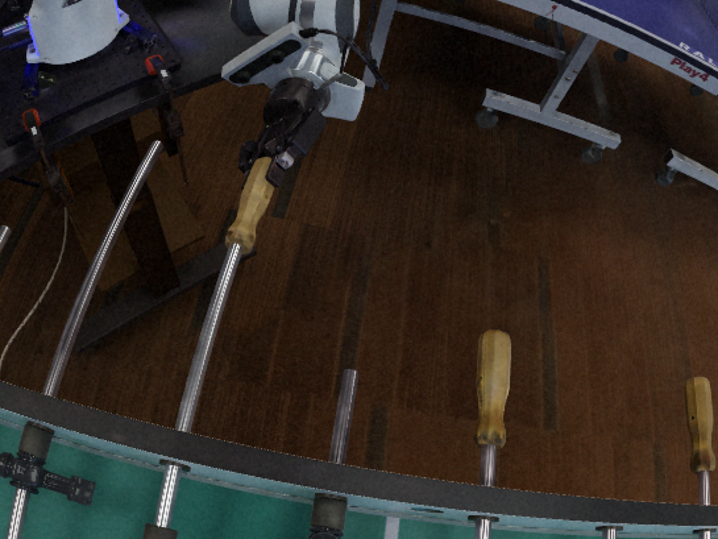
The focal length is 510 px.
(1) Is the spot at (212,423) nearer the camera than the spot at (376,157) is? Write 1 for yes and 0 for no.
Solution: 1
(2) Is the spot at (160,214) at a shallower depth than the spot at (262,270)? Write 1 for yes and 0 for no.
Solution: 1
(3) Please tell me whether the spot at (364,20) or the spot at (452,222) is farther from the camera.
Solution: The spot at (364,20).
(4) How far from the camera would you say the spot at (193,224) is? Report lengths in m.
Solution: About 1.28 m.
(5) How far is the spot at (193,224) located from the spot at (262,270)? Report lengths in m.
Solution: About 0.28 m.
